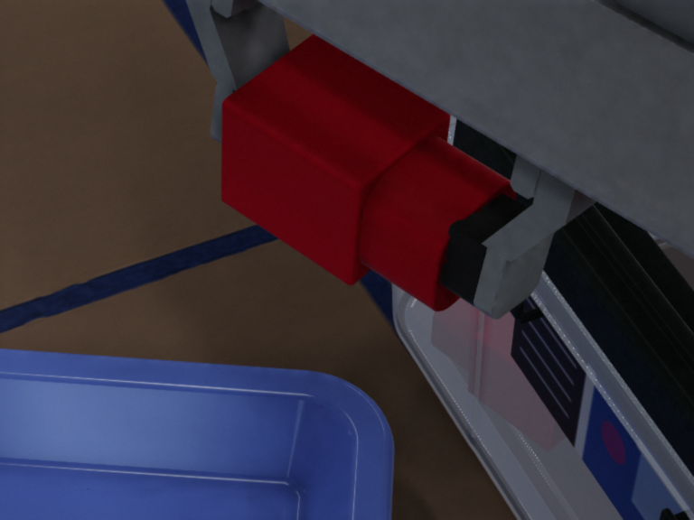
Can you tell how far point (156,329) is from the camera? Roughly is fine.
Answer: I'd estimate 69cm.
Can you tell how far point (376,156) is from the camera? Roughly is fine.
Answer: I'd estimate 39cm.
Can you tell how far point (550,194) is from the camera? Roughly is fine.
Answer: I'd estimate 36cm.
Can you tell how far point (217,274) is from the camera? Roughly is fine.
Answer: I'd estimate 71cm.
